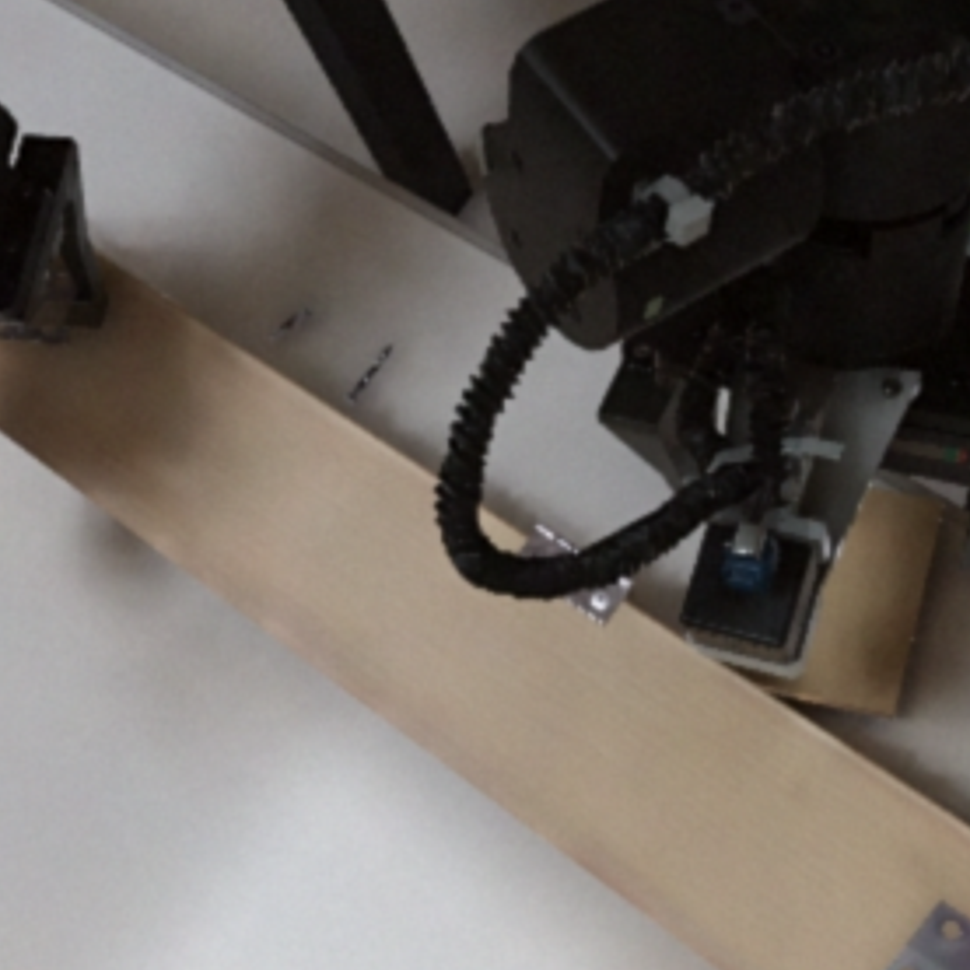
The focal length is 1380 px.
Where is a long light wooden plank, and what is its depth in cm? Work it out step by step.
Location: (341, 513)
Edge pixels: (508, 809), (647, 614)
Apparent span = √((647 - 508)² + (809 - 614)²) = 239 px
True span ≈ 7.9 cm
Distance = focal length · true span / apparent span = 1380 · 7.9 / 239 = 45.6 cm
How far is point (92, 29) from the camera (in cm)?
65.6
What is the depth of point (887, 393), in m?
0.380
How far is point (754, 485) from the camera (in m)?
0.351
